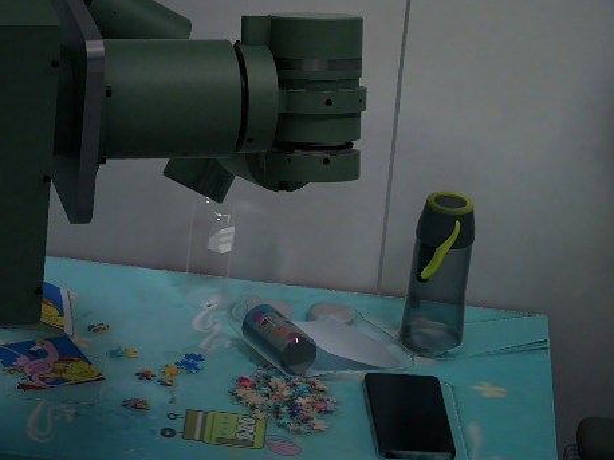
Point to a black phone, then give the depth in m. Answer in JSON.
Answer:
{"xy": [405, 427], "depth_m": 2.920}

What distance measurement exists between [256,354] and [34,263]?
2.102 ft

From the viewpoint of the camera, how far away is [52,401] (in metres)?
2.912

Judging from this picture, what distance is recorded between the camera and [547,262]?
10.461ft

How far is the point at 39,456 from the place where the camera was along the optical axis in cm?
280.8

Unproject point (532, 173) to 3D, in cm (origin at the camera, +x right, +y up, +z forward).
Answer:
(25.4, 6.3, 314.3)

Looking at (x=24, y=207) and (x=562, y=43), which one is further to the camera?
(x=562, y=43)

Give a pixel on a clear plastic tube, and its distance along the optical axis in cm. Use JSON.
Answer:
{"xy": [201, 258], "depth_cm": 311.5}

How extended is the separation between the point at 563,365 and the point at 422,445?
0.403 meters

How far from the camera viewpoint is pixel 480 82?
3.100 metres

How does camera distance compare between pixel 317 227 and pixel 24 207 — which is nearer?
pixel 24 207

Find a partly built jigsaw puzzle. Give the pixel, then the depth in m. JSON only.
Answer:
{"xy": [27, 357], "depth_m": 2.987}

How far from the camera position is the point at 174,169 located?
9.296 feet

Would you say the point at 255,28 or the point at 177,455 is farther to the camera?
the point at 177,455

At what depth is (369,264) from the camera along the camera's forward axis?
320.2cm

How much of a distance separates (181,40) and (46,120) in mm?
172

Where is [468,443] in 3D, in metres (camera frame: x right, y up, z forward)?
(0.169, -0.223, 2.925)

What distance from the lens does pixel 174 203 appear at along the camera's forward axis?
10.442 ft

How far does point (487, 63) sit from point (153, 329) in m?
0.471

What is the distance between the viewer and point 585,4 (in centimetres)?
305.4

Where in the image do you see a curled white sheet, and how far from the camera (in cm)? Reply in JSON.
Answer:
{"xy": [334, 342], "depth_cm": 306.9}
